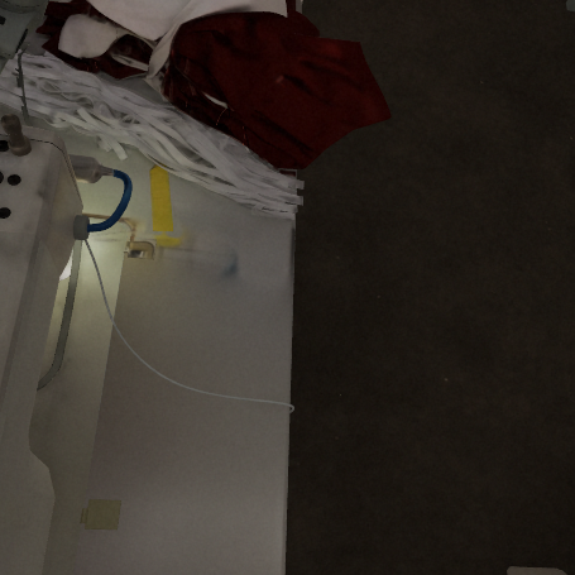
Q1. Distance to the yellow tape strip seen at column 158, row 217 exceeds distance to the point at column 37, row 453 by how much? Tell me briefly.
A1. Roughly 150 millimeters.

Q2. How far apart are the yellow tape strip seen at column 158, row 217 and the loose white strip seen at column 178, row 128 in real space, point to point? Tell me briefly.
A2. About 148 millimeters, straight-line.

Q3. Is it the point at column 171, row 143 or the point at column 25, row 369 that's farther from the camera? Tell me briefly.
A3. The point at column 171, row 143 is the more distant one.

Q4. Which sits in front relative to the camera, the point at column 57, row 320 or the point at column 77, row 75? Tell me briefly.
A4. The point at column 57, row 320 is closer to the camera.

